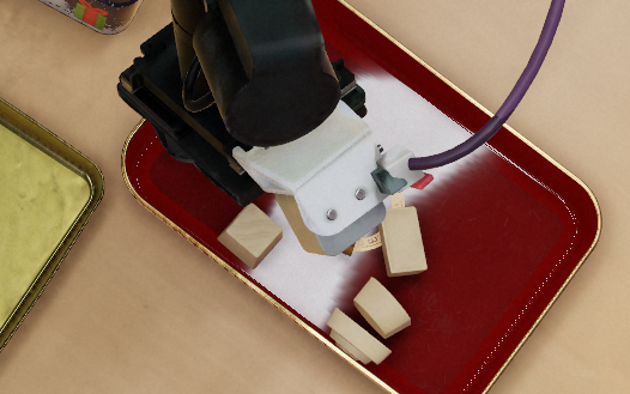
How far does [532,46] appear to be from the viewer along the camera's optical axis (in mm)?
1807

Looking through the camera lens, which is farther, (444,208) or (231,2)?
(444,208)

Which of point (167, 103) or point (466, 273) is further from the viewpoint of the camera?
point (466, 273)

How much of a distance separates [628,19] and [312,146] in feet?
1.013

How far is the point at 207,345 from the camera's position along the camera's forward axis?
1719 millimetres

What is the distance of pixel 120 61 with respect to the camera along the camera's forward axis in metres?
1.759

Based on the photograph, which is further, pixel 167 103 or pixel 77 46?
pixel 77 46

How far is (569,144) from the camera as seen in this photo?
179.3 cm

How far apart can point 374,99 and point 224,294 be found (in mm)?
143

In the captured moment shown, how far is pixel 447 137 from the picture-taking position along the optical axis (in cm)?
177.7

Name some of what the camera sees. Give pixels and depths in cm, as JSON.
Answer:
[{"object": "white chocolate block", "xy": [404, 254], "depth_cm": 173.7}, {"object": "curved white chocolate", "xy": [350, 334], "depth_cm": 170.6}, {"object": "white chocolate cube", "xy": [262, 231], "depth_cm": 172.4}]

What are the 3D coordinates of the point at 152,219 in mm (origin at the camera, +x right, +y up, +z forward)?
(-89, -12, 1734)

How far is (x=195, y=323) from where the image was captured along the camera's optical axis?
67.75 inches

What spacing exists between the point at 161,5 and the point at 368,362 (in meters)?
0.235

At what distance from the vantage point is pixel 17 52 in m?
1.749

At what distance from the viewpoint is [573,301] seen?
1.765 m

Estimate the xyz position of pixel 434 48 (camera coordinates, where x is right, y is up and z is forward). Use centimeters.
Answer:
(6.7, 8.4, 179.6)

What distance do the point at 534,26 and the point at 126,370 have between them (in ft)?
1.030
